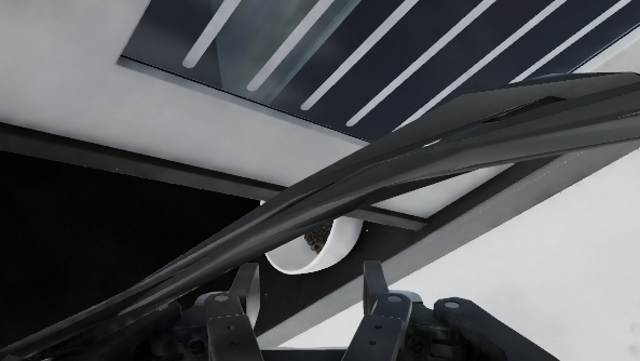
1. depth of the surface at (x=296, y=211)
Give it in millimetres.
It's 83 millimetres away.
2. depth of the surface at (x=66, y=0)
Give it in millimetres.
It's 156 millimetres away.
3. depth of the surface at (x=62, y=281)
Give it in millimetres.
It's 462 millimetres away.
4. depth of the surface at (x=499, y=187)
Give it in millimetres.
It's 334 millimetres away.
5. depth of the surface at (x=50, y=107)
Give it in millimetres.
It's 193 millimetres away.
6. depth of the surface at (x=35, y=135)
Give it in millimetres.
It's 202 millimetres away.
